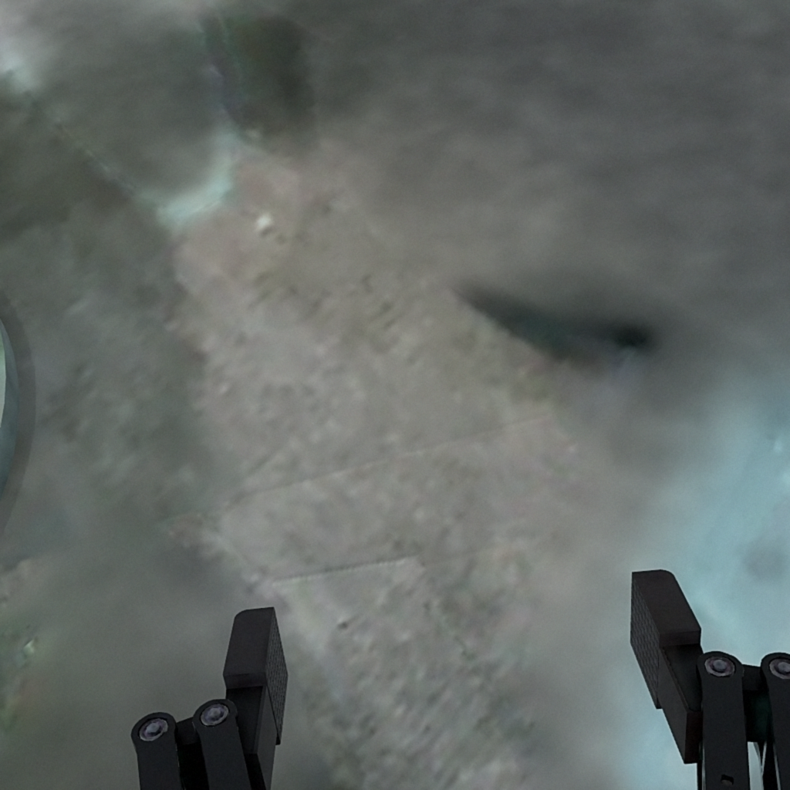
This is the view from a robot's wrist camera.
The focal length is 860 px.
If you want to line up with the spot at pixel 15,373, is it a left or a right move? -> Left
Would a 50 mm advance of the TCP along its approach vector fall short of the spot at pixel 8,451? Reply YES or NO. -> YES
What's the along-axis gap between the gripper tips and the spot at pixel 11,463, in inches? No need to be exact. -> 3 in
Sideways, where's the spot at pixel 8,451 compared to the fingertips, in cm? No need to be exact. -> Left: 12 cm
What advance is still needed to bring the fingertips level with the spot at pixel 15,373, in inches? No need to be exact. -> 4 in
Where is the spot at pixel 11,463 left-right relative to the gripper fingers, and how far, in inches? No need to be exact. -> Left: 5 in
